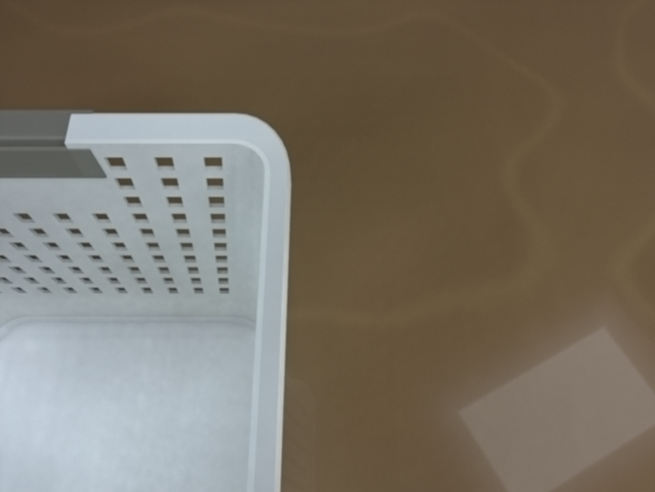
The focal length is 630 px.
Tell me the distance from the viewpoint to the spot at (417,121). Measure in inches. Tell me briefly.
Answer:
Looking through the camera, the spot at (417,121) is about 22.1 inches away.
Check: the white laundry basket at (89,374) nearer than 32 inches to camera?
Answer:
yes
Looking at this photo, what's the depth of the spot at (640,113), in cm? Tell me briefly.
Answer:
The spot at (640,113) has a depth from the camera of 56.4 centimetres.
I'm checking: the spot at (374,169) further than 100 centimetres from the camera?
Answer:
no
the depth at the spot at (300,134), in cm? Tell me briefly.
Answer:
The spot at (300,134) sits 55.6 centimetres from the camera.
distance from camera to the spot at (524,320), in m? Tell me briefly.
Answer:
The spot at (524,320) sits 0.481 metres from the camera.
